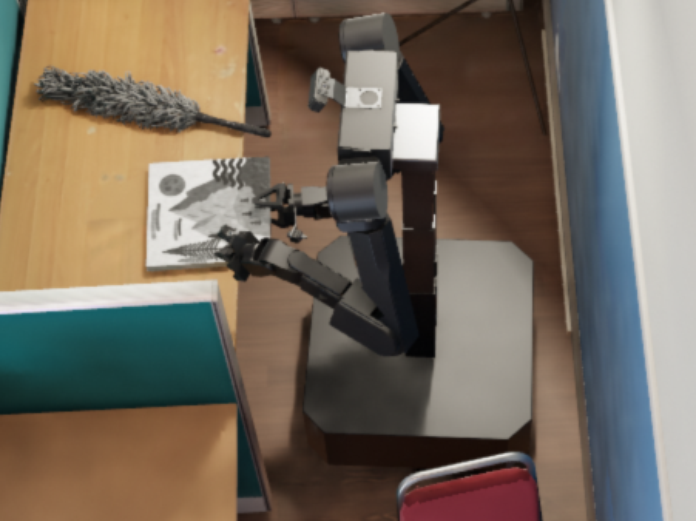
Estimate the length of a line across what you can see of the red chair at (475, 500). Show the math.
Real span ≈ 32.7 cm
Endpoints: (396, 500), (540, 500)
Span in the image = 540 - 396 = 144 px
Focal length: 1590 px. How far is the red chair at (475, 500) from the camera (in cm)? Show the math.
Depth = focal length × real span / span in the image = 1590 × 32.7 / 144 = 361.1 cm
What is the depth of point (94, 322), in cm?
332.2
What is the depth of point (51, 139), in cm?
405.6
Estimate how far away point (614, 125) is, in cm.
356.0
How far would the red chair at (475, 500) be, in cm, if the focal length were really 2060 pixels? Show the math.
Depth = focal length × real span / span in the image = 2060 × 32.7 / 144 = 467.8 cm
